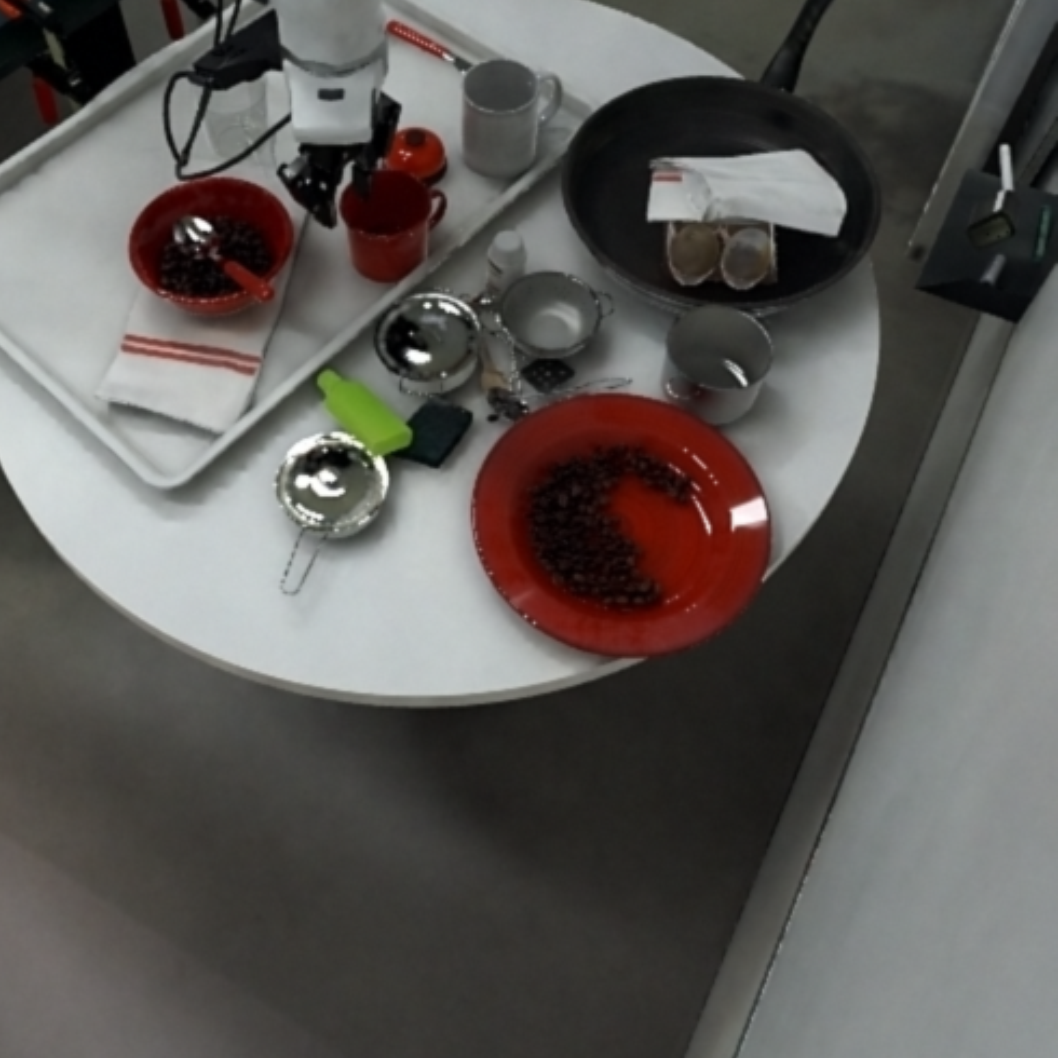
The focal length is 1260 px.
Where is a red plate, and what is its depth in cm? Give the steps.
Position in the image: (698, 590)
Opposite edges: (470, 525), (770, 525)
Size in pixels = 770 - 470 = 300 px
Real size ~ 25.8 cm
Distance from the camera = focal length * real size / size in pixels = 1260 * 25.8 / 300 = 108.4 cm
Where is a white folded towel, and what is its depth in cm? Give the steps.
Position in the image: (735, 195)
Opposite edges: (652, 178), (844, 196)
Size in pixels = sqrt((844 - 652)**2 + (196 - 178)**2) = 193 px
Real size ~ 18.0 cm
Distance from the camera = focal length * real size / size in pixels = 1260 * 18.0 / 193 = 117.5 cm
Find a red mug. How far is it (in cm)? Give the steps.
Position in the image: (391, 216)
Opposite edges: (363, 276), (405, 173)
Size in pixels = sqrt((405 - 363)**2 + (276 - 173)**2) = 111 px
Real size ~ 11.0 cm
Distance from the camera = focal length * real size / size in pixels = 1260 * 11.0 / 111 = 124.9 cm
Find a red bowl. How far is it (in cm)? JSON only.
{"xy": [150, 242], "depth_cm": 127.0}
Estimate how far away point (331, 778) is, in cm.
173.9
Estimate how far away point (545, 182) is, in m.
1.345
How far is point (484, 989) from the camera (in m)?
1.584
